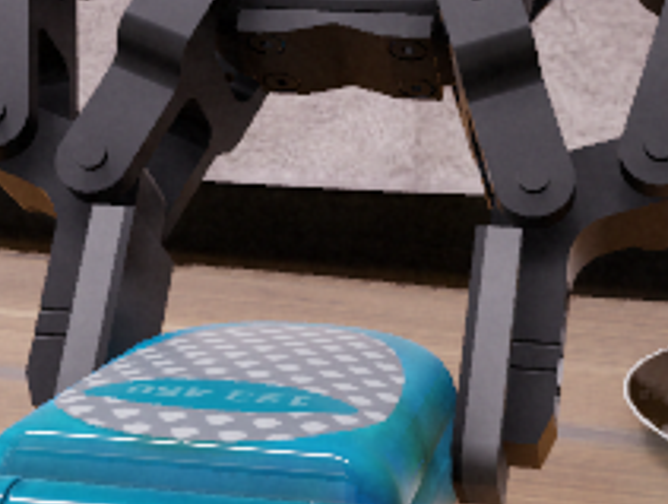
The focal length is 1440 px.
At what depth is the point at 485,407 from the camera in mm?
199

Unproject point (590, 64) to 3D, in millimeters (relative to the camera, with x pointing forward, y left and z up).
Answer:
(724, -129, 93)

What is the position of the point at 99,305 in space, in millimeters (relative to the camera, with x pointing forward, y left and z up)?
(215, 35, -8)

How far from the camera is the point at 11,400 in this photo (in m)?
0.570

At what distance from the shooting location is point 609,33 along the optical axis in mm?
719

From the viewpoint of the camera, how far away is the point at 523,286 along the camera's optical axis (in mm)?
210

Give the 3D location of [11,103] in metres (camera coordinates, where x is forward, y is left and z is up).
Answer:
(0.231, 0.050, 0.023)

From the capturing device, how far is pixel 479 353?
7.97 inches

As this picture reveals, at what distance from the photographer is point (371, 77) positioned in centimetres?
24.1

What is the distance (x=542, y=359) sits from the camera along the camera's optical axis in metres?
0.205

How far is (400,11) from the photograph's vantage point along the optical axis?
0.745 ft

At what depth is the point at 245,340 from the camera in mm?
205
